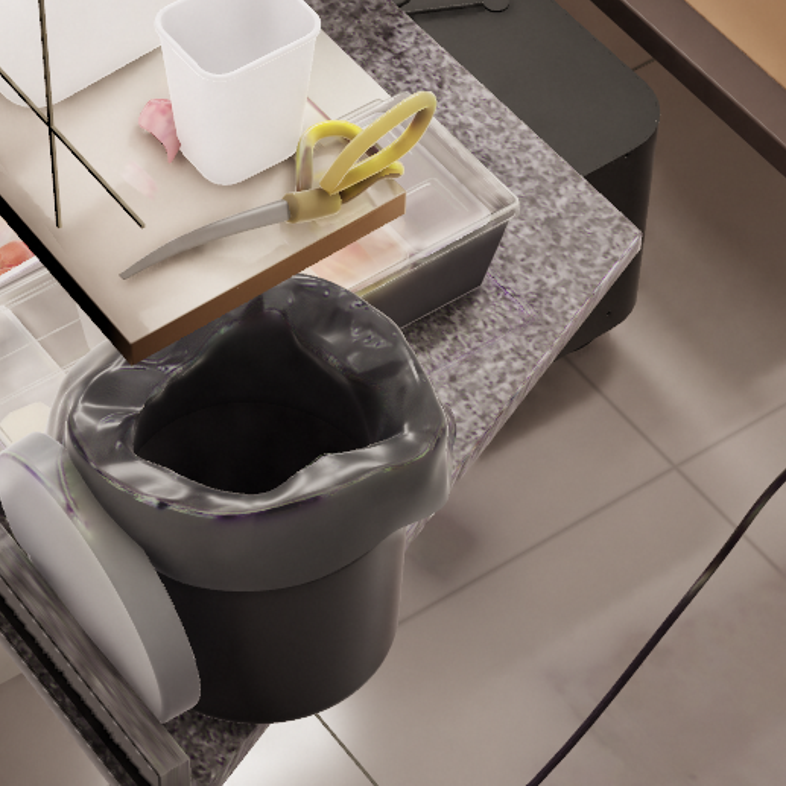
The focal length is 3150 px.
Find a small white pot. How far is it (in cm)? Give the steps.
Location: (213, 58)
Edges: (168, 90), (311, 61)
Apparent span = sqrt((311 - 168)^2 + (90 - 61)^2) = 146 px
Real span ≈ 8.5 cm
Depth = focal length * real span / apparent span = 3150 * 8.5 / 146 = 183.4 cm
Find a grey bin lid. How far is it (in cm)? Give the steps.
Location: (164, 674)
Edges: (5, 448), (197, 700)
Apparent span = sqrt((197 - 5)^2 + (700 - 448)^2) = 317 px
Real span ≈ 21.4 cm
Depth = focal length * real span / apparent span = 3150 * 21.4 / 317 = 212.6 cm
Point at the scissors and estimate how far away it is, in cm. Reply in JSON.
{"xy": [321, 201], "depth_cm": 179.8}
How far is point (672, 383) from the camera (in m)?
3.58
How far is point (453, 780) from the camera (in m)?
3.25
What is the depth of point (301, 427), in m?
2.24
